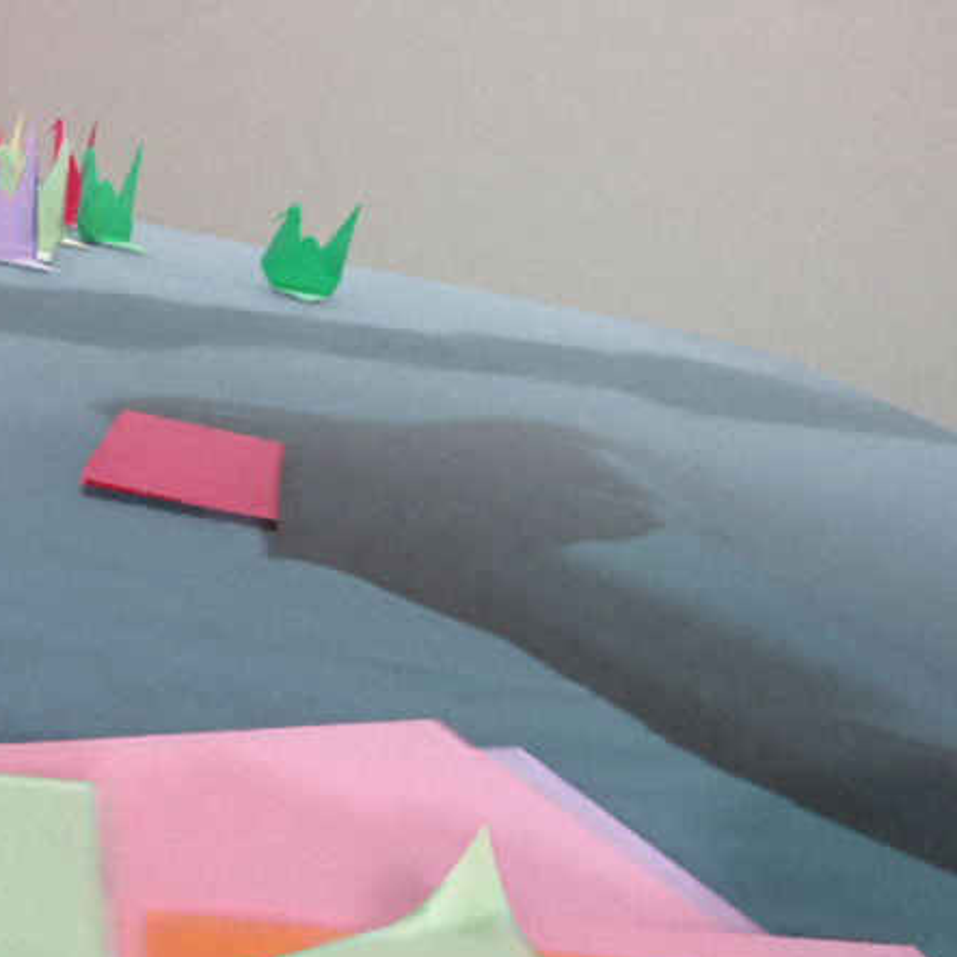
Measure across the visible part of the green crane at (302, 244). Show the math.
Physical size ≈ 3.2 cm
Opposite edges: (274, 237), (345, 256)
Apparent size = √((345 − 274)² + (256 − 237)²) = 73 px
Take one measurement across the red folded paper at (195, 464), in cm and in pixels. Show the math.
Physical size ≈ 3.6 cm
Opposite edges: (99, 446), (280, 480)
Apparent size = √((280 − 99)² + (480 − 446)²) = 184 px
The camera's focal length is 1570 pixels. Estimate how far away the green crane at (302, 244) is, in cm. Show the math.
Distance = focal length × physical size ÷ apparent size = 1570 × 3.2 ÷ 73 = 68.8 cm
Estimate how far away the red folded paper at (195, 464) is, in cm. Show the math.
Distance = focal length × physical size ÷ apparent size = 1570 × 3.6 ÷ 184 = 30.7 cm
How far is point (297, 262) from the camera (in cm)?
68.2
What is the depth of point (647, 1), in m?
2.097
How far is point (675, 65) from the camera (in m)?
2.123
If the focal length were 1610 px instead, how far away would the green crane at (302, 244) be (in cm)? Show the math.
Distance = focal length × physical size ÷ apparent size = 1610 × 3.2 ÷ 73 = 70.6 cm
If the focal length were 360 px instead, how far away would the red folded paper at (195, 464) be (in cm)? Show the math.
Distance = focal length × physical size ÷ apparent size = 360 × 3.6 ÷ 184 = 7.0 cm
